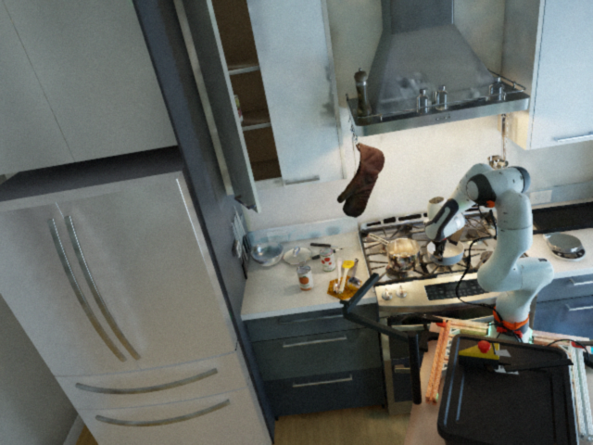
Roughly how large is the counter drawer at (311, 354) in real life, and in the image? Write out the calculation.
Actual span ≈ 66.1 cm
Opposite edges: (257, 361), (378, 346)
Apparent span = √((378 - 257)² + (361 - 346)²) = 122 px
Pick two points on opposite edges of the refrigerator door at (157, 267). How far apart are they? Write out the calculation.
Actual span ≈ 47.2 cm
Opposite edges: (90, 290), (208, 251)
Apparent span = √((208 - 90)² + (290 - 251)²) = 124 px
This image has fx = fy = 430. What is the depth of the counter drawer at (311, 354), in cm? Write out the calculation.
Distance from the camera = focal length · actual span / apparent span = 430 · 66.1 / 122 = 233.0 cm
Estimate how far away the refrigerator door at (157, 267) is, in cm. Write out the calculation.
Distance from the camera = focal length · actual span / apparent span = 430 · 47.2 / 124 = 163.7 cm
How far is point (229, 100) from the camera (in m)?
1.737
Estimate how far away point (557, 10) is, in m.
1.779
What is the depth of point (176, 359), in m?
1.987
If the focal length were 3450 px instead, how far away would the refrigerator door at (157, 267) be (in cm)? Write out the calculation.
Distance from the camera = focal length · actual span / apparent span = 3450 · 47.2 / 124 = 1313.2 cm
